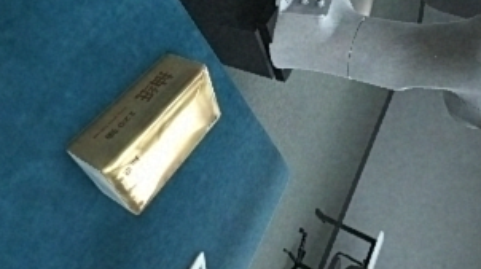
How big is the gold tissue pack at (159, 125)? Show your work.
Real size ≈ 16.6 cm
Edge pixels: (96, 184), (210, 79)
Size in pixels = √((210 − 96)² + (184 − 79)²) = 155 px
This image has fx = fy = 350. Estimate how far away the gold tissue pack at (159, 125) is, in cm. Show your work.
Distance from the camera = focal length × real size / size in pixels = 350 × 16.6 / 155 = 37.5 cm
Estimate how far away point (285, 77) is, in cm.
71.2
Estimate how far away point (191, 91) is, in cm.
38.7
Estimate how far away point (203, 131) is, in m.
0.426
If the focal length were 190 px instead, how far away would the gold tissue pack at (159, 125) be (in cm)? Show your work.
Distance from the camera = focal length × real size / size in pixels = 190 × 16.6 / 155 = 20.3 cm
